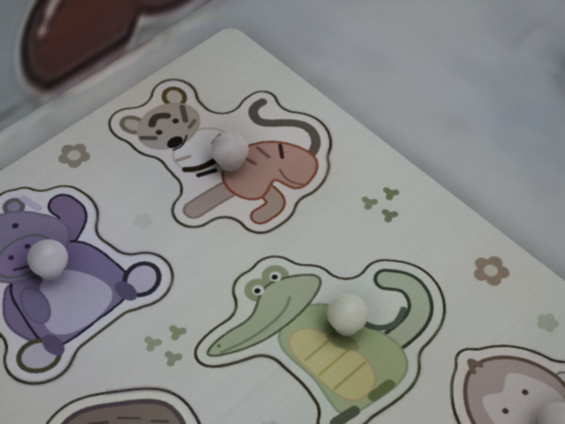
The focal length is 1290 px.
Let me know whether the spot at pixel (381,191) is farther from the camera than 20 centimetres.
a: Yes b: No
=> a
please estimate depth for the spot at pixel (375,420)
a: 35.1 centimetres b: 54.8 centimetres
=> a
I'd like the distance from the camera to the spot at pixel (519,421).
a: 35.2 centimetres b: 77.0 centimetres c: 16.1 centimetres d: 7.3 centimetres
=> a
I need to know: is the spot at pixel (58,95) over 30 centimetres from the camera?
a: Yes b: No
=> a
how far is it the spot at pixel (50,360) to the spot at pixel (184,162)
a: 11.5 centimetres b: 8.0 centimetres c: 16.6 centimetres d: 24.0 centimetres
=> b
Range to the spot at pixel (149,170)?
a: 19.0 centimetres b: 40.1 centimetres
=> b
